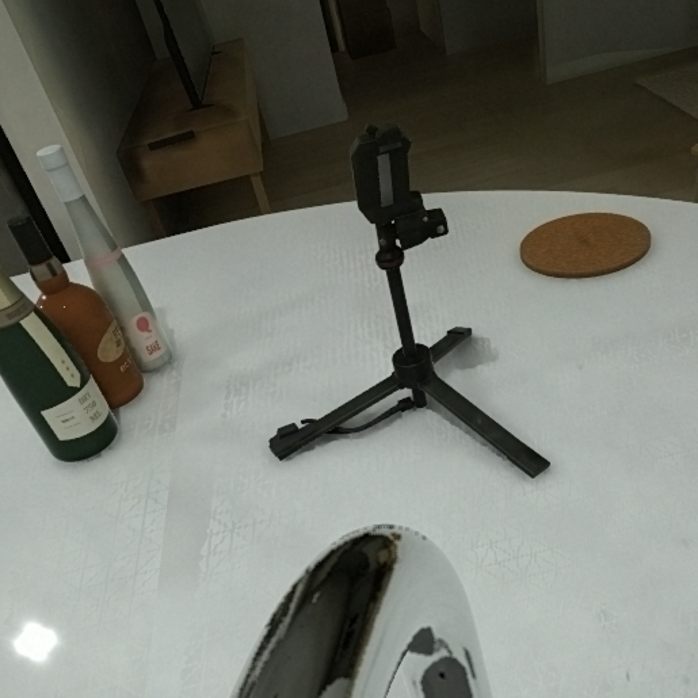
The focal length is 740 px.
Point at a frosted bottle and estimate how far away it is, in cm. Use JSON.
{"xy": [147, 344], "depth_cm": 100.7}
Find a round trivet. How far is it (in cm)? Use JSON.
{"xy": [588, 256], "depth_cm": 101.6}
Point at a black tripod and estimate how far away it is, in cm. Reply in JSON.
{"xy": [373, 194], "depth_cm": 67.9}
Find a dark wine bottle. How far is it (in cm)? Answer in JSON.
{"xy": [31, 350], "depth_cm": 81.6}
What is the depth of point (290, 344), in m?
1.02
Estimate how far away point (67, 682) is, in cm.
65.2
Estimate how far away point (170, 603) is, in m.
0.70
